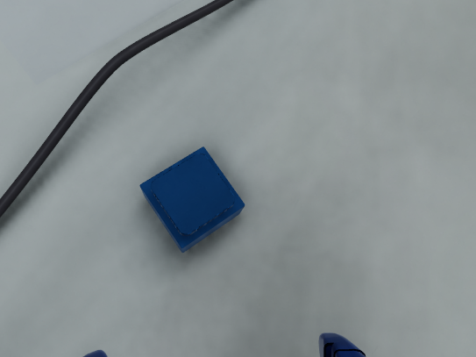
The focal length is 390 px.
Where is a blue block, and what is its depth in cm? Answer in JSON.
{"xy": [188, 196], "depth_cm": 16.0}
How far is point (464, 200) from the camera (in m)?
0.21
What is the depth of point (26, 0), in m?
0.20
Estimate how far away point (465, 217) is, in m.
0.20
